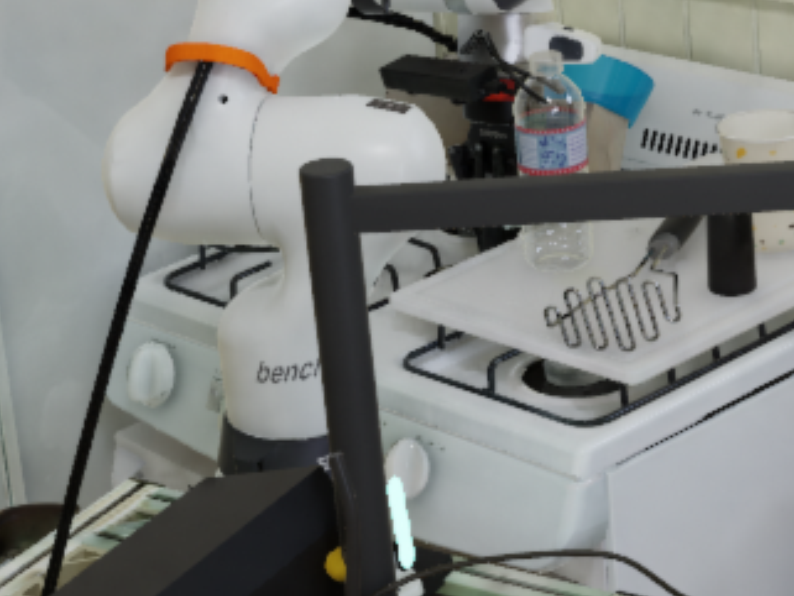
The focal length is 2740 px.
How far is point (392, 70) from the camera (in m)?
2.54
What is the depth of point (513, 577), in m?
2.10
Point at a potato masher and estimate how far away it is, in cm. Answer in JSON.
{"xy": [676, 228], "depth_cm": 243.0}
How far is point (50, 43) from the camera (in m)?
2.61
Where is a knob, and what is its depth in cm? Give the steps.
Position in the image: (142, 374)
Opposite edges: (149, 341), (149, 404)
Span in pixels = 404 - 341 = 63 px
True span ≈ 6.1 cm
Distance from the camera = focal length * true span / span in pixels = 2740 * 6.1 / 63 = 265.3 cm
